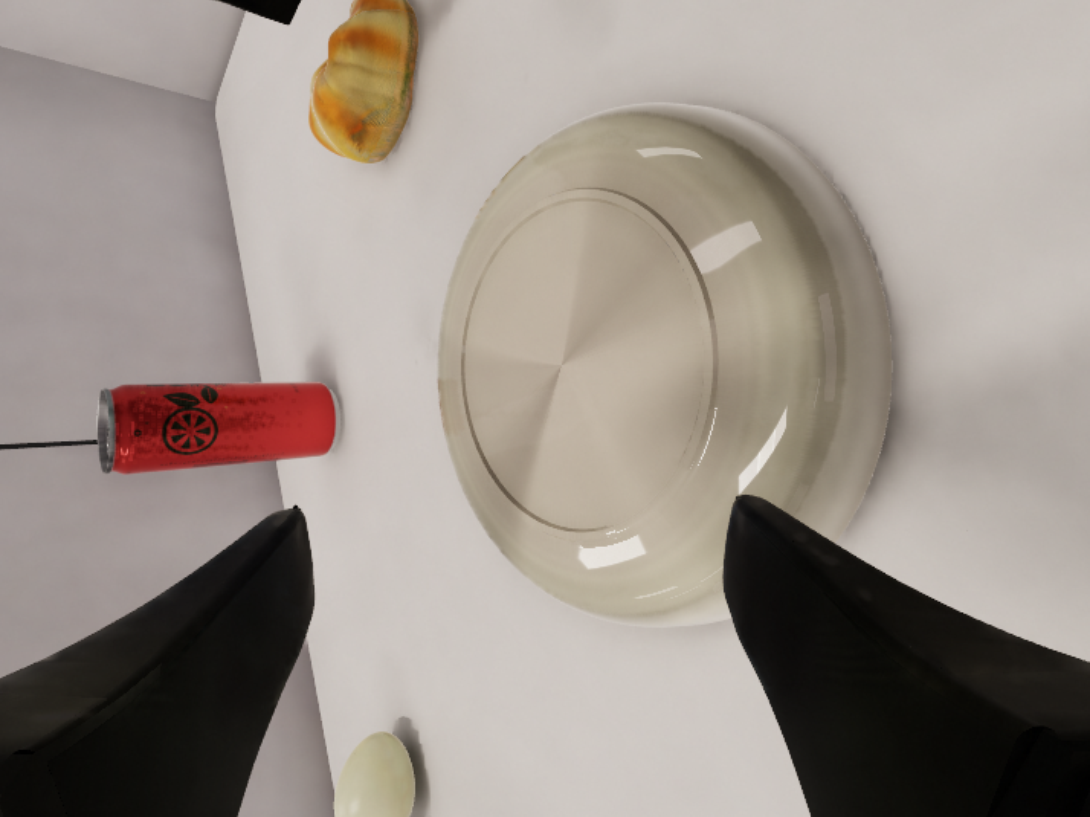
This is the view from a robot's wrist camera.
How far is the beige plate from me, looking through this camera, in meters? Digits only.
0.236
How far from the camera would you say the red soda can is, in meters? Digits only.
0.384
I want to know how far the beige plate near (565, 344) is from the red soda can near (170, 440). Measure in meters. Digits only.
0.281
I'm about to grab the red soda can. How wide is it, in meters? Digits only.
0.055
